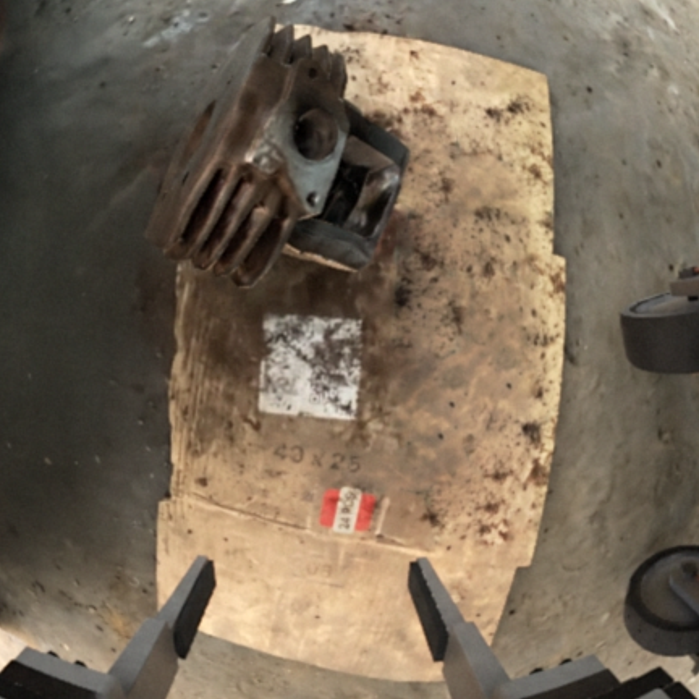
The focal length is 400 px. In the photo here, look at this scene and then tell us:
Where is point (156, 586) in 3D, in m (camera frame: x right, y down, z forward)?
(-0.227, 0.287, 0.378)

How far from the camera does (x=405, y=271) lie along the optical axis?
33.1 centimetres

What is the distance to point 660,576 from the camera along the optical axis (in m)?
0.31

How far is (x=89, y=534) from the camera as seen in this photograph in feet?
1.23

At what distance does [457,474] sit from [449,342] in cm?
12.2

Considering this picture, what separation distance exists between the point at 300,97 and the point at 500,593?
1.502ft

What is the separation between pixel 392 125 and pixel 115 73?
0.33m

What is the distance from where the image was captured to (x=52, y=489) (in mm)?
367

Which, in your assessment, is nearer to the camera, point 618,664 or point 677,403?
point 677,403

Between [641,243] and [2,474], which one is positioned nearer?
[641,243]

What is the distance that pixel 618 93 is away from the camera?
1.063 ft

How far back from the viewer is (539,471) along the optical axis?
13.35 inches

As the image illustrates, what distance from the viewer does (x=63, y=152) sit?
32.9 cm

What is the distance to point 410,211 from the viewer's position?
0.33 metres

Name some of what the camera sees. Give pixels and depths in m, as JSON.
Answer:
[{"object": "finned engine cylinder", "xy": [243, 152], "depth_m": 0.164}]

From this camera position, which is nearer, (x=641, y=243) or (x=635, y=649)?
(x=641, y=243)

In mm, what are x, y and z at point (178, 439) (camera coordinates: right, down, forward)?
(-165, 88, 354)

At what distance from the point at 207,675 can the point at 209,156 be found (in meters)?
0.60
